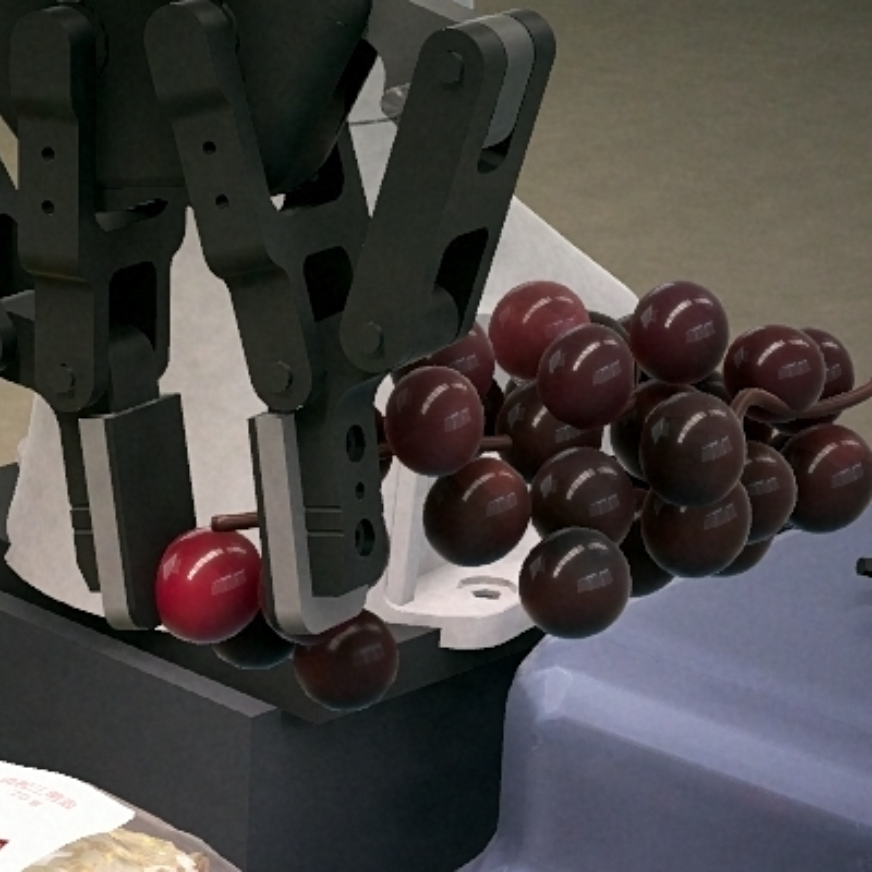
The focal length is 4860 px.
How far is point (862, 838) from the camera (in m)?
1.203
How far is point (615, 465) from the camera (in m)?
0.852
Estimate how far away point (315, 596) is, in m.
0.807
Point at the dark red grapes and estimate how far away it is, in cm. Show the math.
Pixel: (707, 456)
Endpoints: (566, 285), (689, 577)
Size in pixels = √((689 − 566)² + (577 − 285)²) = 317 px
True size ≈ 5.9 cm
Distance = focal length × true size / size in pixels = 4860 × 5.9 / 317 = 90.5 cm
